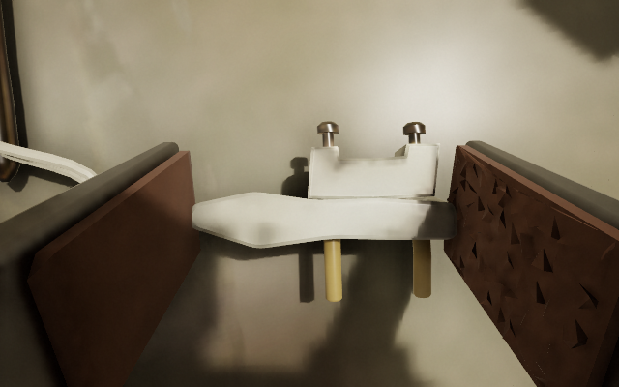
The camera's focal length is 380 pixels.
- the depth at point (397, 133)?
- 109 millimeters
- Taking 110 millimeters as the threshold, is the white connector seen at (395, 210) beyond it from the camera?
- no
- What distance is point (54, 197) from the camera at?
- 50 millimeters
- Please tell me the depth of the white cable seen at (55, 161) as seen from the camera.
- 94 millimeters
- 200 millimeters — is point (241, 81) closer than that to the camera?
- yes
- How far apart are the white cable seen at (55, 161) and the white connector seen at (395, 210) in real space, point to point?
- 82 millimeters
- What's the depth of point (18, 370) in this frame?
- 38 millimeters
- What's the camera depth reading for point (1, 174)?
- 98 millimeters
